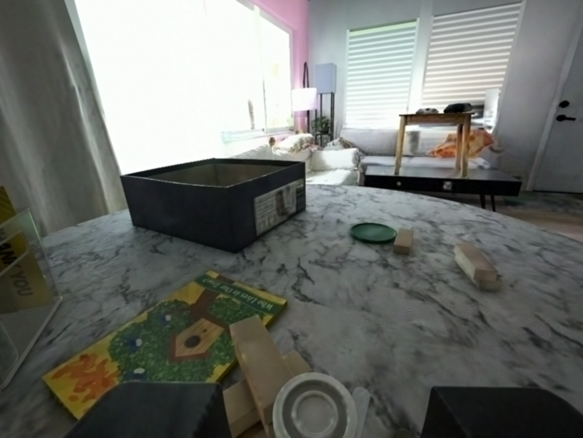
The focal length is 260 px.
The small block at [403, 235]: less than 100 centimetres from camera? yes
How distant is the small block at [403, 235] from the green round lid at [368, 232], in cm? 7
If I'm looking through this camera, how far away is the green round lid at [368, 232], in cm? 50
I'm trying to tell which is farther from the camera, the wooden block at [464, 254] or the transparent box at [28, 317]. wooden block
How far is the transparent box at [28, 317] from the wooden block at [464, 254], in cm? 53
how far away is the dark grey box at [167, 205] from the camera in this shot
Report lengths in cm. 50
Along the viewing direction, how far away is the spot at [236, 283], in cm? 35
